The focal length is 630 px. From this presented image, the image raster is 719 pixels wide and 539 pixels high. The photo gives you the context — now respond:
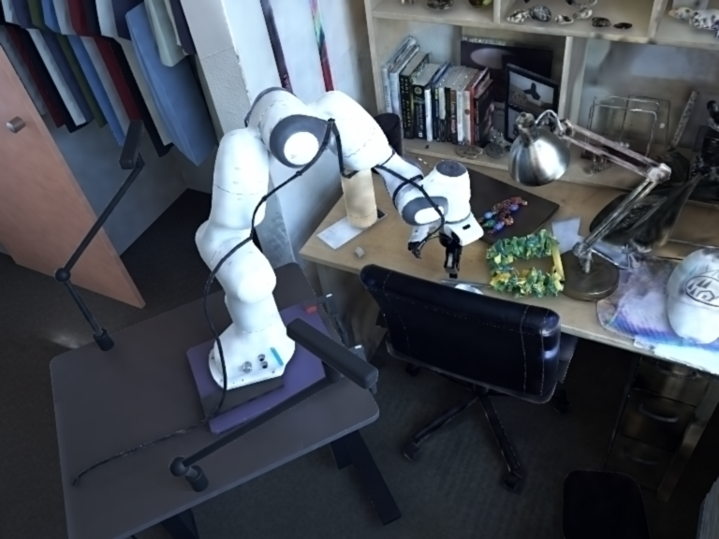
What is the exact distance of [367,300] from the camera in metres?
2.340

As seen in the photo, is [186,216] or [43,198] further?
[186,216]

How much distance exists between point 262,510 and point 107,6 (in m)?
1.665

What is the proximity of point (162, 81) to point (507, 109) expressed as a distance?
1073 mm

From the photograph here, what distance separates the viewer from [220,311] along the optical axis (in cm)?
180.6

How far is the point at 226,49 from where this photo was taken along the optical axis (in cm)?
158.1

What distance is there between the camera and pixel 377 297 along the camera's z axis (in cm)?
166.3

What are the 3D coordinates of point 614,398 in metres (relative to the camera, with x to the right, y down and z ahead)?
(0.915, 0.462, 2.269)

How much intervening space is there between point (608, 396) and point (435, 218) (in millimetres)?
1217

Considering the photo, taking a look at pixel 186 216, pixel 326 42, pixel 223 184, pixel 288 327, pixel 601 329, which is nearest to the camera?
pixel 288 327

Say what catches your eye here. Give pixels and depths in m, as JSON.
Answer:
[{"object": "silver desk lamp", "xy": [533, 146], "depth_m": 1.450}, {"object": "white paper slip", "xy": [337, 237], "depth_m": 1.929}, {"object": "black office chair", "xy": [459, 339], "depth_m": 1.669}, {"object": "desk drawer", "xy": [667, 418], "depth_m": 1.704}]

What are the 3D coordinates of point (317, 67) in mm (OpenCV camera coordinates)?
(-127, -615, 1930)

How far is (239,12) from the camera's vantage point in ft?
5.075

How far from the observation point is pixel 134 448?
58.51 inches

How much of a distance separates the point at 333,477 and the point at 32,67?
1.808 metres

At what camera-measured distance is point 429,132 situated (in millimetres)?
2168

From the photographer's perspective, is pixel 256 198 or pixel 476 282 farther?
pixel 476 282

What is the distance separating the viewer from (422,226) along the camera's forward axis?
5.181ft
